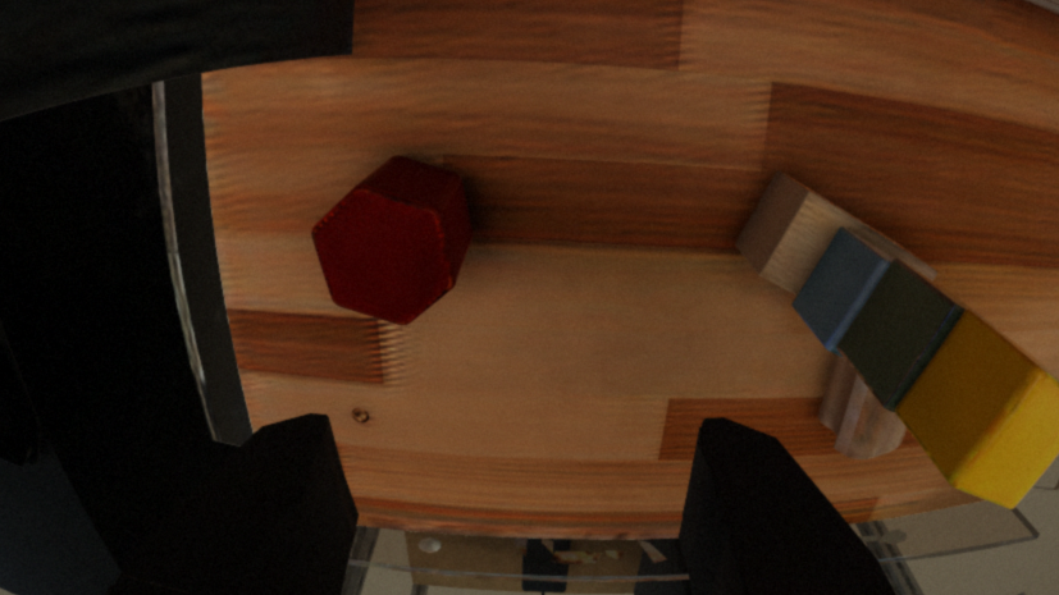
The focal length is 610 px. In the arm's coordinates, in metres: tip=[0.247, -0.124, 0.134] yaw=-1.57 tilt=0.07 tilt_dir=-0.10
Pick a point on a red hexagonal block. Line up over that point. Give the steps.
Red hexagonal block: at (371, 270)
Going straight down, the gripper lands at: (535, 224)
Offset right in the image ≈ -0.044 m
Offset up in the image ≈ 0.000 m
Image right, in the arm's axes = (cos(yaw), sin(yaw)) = (cos(-1.57), sin(-1.57)) = (0.001, -1.000)
Image up, in the arm's axes = (-sin(yaw), cos(yaw)) = (1.000, 0.001)
Move = offset right × image right + offset up × image up = -0.044 × (0.001, -1.000) + 0.000 × (1.000, 0.001) = (0.000, 0.044) m
New position = tip + move = (0.247, -0.124) + (0.000, 0.044) = (0.247, -0.080) m
Length of the move = √(0.000² + 0.044²) = 0.044 m
Lined up before moving (within 0.02 m)? 0.044 ≥ 0.02, so no
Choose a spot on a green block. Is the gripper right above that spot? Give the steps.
Green block: at (904, 311)
Going straight down, the gripper lands at: (535, 224)
Offset right in the image ≈ 0.090 m
Offset up in the image ≈ 0.002 m
Image right, in the arm's axes = (cos(yaw), sin(yaw)) = (cos(-1.57), sin(-1.57)) = (0.001, -1.000)
Image up, in the arm's axes = (-sin(yaw), cos(yaw)) = (1.000, 0.001)
Move = offset right × image right + offset up × image up = 0.090 × (0.001, -1.000) + 0.002 × (1.000, 0.001) = (0.002, -0.090) m
New position = tip + move = (0.247, -0.124) + (0.002, -0.090) = (0.249, -0.214) m
Length of the move = √(0.002² + (-0.090)²) = 0.090 m
Lined up (within 0.02 m)? 0.090 ≥ 0.02, so no
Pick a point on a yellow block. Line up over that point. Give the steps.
Yellow block: at (985, 429)
Going straight down, the gripper lands at: (535, 224)
Offset right in the image ≈ 0.089 m
Offset up in the image ≈ -0.004 m
Image right, in the arm's axes = (cos(yaw), sin(yaw)) = (cos(-1.57), sin(-1.57)) = (0.001, -1.000)
Image up, in the arm's axes = (-sin(yaw), cos(yaw)) = (1.000, 0.001)
Move = offset right × image right + offset up × image up = 0.089 × (0.001, -1.000) + (-0.004) × (1.000, 0.001) = (-0.004, -0.089) m
New position = tip + move = (0.247, -0.124) + (-0.004, -0.089) = (0.243, -0.213) m
Length of the move = √((-0.004)² + (-0.089)²) = 0.089 m
Lined up before moving (within 0.02 m)? 0.089 ≥ 0.02, so no
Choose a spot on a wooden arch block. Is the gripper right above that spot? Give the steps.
Wooden arch block: at (793, 247)
Going straight down, the gripper lands at: (535, 224)
Offset right in the image ≈ 0.077 m
Offset up in the image ≈ 0.002 m
Image right, in the arm's axes = (cos(yaw), sin(yaw)) = (cos(-1.57), sin(-1.57)) = (0.001, -1.000)
Image up, in the arm's axes = (-sin(yaw), cos(yaw)) = (1.000, 0.001)
Move = offset right × image right + offset up × image up = 0.077 × (0.001, -1.000) + 0.002 × (1.000, 0.001) = (0.002, -0.077) m
New position = tip + move = (0.247, -0.124) + (0.002, -0.077) = (0.249, -0.201) m
Length of the move = √(0.002² + (-0.077)²) = 0.077 m
Lined up (within 0.02 m)? 0.077 ≥ 0.02, so no
